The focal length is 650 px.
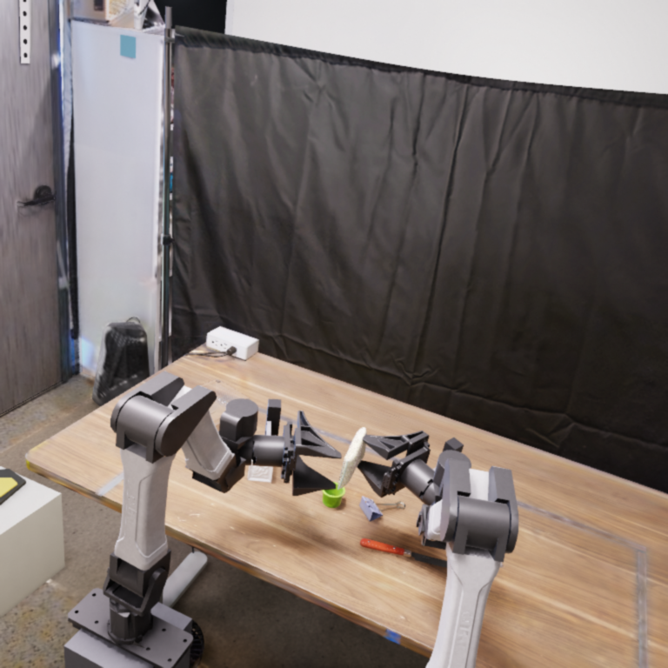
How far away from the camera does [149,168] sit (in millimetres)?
2741

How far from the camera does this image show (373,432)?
1.66 m

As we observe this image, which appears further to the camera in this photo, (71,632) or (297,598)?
(297,598)

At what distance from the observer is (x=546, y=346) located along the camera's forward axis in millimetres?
1622

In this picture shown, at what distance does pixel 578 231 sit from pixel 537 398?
0.44 m

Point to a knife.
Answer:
(377, 547)

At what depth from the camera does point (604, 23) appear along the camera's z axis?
1937 millimetres

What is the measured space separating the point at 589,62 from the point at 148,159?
1723 millimetres

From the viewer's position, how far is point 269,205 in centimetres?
175.5

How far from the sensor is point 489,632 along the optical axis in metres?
1.15

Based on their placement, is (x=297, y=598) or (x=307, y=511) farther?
(x=297, y=598)

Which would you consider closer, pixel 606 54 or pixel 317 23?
pixel 606 54

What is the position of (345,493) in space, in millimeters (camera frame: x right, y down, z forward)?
(26, 349, 1429)

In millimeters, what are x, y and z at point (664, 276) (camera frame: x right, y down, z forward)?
(746, -131, 1476)

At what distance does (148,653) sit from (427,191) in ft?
3.78

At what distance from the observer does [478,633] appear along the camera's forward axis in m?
0.84

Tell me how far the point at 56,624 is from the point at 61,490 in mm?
634

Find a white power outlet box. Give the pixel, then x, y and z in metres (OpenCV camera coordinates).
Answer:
[215,341], at (-0.349, 0.022, 1.917)

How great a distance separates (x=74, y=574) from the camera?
2.20 meters
